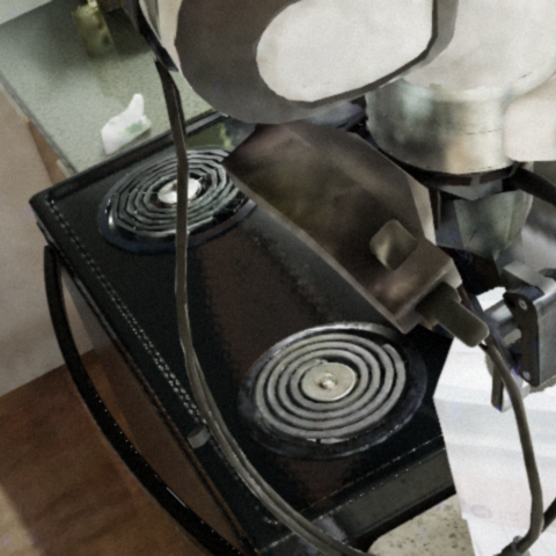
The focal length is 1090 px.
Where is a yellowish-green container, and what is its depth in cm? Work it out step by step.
Location: (94, 21)
Endpoints: (83, 4), (102, 55)
Apparent size = sqrt((102 - 83)^2 + (55 - 4)^2) = 54 px
Real size ≈ 9.6 cm
Depth = focal length * real size / apparent size = 1090 * 9.6 / 54 = 193.8 cm
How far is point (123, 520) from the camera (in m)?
2.259
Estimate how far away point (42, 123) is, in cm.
184.2
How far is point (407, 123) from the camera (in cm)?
48.1
